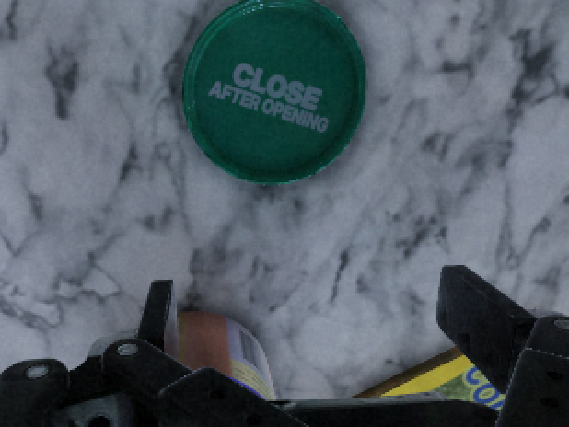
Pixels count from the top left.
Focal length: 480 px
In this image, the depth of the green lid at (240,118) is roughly 230mm.
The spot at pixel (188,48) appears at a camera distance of 221mm.
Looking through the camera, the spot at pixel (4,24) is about 204mm away.
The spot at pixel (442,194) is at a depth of 264mm.
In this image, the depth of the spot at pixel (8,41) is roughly 206mm.
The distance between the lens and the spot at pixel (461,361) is 286mm.
